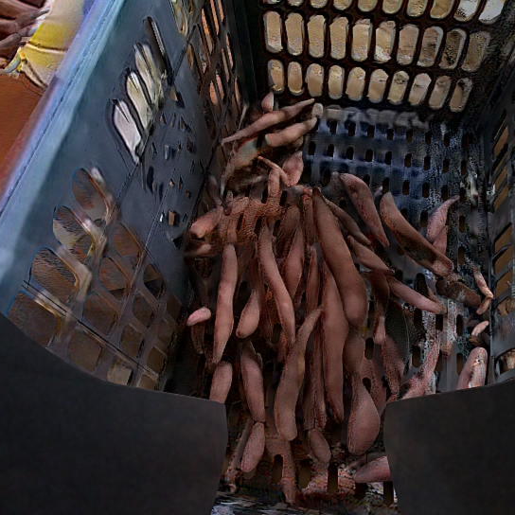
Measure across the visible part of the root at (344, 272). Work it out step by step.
Actual span: about 13.1 cm
Endpoints: (313, 186), (362, 323)
Span in pixels = sqrt((362 - 313)^2 + (323 - 186)^2) = 145 px
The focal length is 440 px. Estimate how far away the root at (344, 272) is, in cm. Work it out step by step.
Depth = focal length * actual span / span in pixels = 440 * 13.1 / 145 = 39.8 cm
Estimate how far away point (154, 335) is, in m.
0.368
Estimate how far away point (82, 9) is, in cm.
30.2
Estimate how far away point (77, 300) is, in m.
0.250
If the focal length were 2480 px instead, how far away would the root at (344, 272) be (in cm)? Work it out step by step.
Depth = focal length * actual span / span in pixels = 2480 * 13.1 / 145 = 224.1 cm
